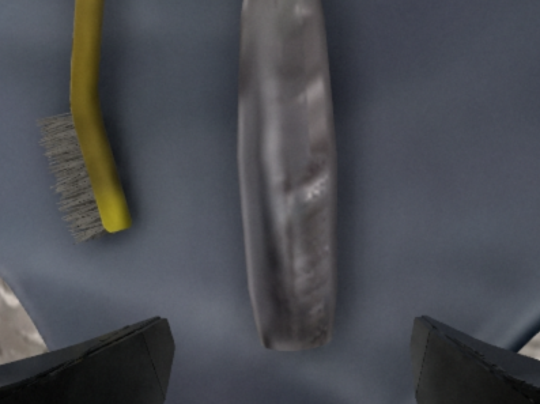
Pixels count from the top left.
- Question for the scene: gripper goes 0.8 inches ahead in its facing direction — is the screwdriver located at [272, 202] still beyond it?
- yes
- What's the straight-line gap from fingertip to point [240, 253]? Round it. Spell it out.
- three inches
- How far is the fingertip position from the small yellow brush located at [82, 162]? Round it. Spell it out.
- four inches
